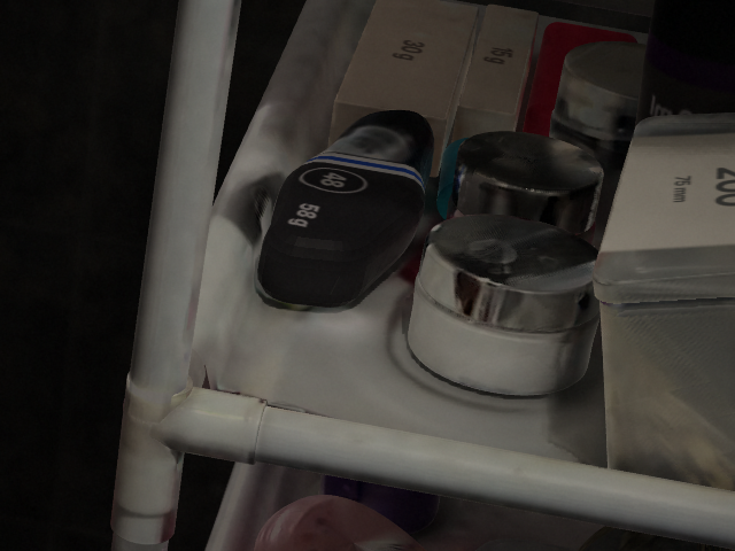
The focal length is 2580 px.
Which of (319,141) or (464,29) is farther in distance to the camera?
(464,29)

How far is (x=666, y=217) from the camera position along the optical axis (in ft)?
2.389

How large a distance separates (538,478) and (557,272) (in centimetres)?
9.3

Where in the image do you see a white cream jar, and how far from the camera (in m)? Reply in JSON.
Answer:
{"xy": [546, 366], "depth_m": 0.781}

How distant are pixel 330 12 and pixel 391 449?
349 millimetres

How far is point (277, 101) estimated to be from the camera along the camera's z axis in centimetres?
92.8

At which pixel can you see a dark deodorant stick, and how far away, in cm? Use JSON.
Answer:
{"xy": [368, 179], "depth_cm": 85.0}

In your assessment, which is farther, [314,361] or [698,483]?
[314,361]

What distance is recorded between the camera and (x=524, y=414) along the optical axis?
776 mm

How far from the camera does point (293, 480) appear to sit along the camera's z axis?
1.160 meters

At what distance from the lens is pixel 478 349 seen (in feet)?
2.551

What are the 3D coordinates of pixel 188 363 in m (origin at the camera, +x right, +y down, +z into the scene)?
(-0.049, 0.024, 0.713)

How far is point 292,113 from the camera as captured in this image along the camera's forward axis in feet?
3.026

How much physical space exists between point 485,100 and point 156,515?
274 millimetres

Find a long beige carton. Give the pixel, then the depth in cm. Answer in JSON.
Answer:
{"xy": [495, 107], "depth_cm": 94.1}

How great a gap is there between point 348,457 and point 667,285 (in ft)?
0.330

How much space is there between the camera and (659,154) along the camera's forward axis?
770 mm

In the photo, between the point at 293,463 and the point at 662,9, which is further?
the point at 662,9

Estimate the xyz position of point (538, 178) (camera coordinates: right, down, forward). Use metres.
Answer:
(0.056, -0.032, 0.840)

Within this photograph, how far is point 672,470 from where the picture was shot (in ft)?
2.397
